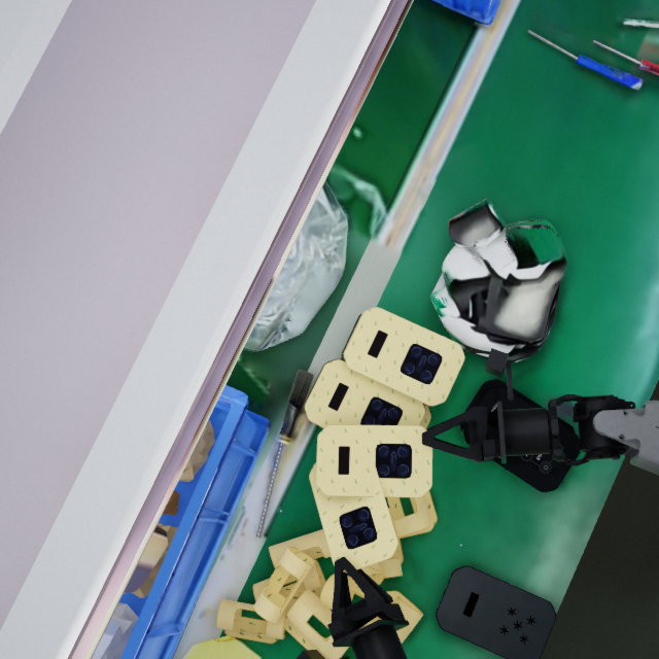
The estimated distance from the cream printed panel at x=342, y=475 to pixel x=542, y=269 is 0.4 m.
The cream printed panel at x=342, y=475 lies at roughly 1.4 m from the camera.
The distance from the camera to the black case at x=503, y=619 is 1.5 m.
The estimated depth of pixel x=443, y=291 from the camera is 1.5 m.
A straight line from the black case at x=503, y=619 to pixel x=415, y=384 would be 0.3 m long.
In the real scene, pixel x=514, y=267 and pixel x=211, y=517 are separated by 0.5 m, point to point.
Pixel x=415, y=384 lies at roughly 1.4 m from the camera.
